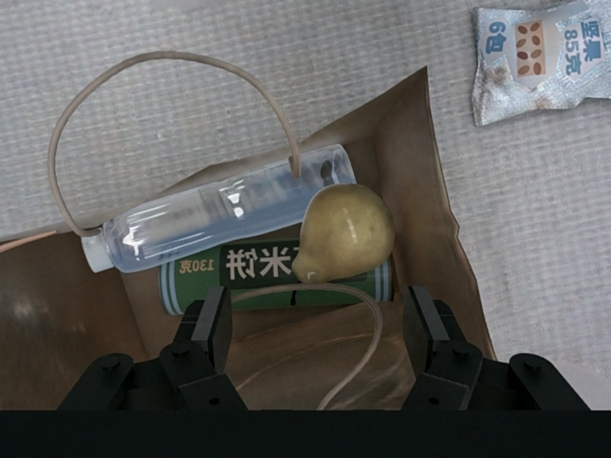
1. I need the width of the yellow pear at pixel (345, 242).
It's about 7.5 cm across.
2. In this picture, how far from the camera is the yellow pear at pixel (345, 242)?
Somewhere near 40.8 cm.
